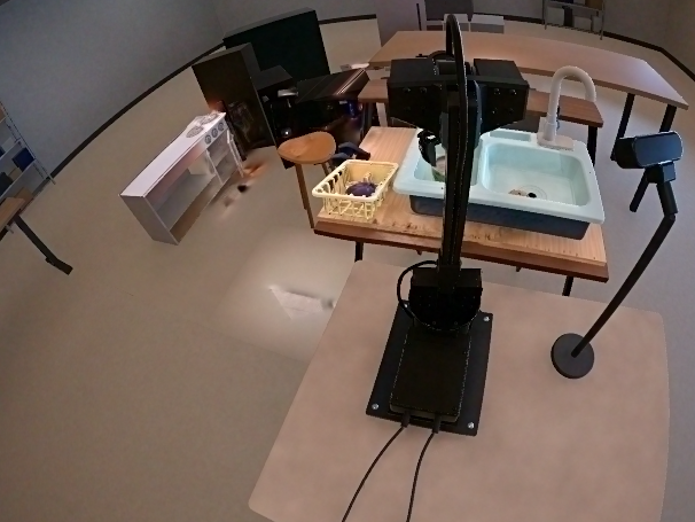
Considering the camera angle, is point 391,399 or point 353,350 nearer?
point 391,399

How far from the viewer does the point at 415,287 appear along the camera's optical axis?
16.07 inches

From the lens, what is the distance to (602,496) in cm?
28.8

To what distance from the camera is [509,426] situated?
395 millimetres

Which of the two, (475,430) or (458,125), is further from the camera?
(475,430)

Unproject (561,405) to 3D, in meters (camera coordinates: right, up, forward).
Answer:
(0.307, -0.208, 0.391)

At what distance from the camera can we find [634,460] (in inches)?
11.82

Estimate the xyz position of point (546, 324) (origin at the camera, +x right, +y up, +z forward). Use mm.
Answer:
(320, -101, 476)

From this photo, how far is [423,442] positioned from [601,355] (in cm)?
31.3

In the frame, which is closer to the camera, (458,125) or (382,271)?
(458,125)

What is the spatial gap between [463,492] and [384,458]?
119 mm

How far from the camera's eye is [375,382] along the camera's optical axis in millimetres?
470

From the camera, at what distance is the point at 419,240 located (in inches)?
24.85

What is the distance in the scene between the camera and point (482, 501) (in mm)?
338

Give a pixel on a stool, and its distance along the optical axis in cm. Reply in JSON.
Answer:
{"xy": [313, 146], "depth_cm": 149.4}

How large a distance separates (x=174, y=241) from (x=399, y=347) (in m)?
1.863

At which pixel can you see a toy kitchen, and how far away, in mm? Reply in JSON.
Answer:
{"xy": [164, 217], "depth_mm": 1984}

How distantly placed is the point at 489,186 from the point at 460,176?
0.437 meters

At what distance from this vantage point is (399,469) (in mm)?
392

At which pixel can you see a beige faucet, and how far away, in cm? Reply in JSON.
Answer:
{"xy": [553, 115], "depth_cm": 56.1}

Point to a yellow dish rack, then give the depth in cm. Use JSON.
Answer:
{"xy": [362, 172], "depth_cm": 73.8}
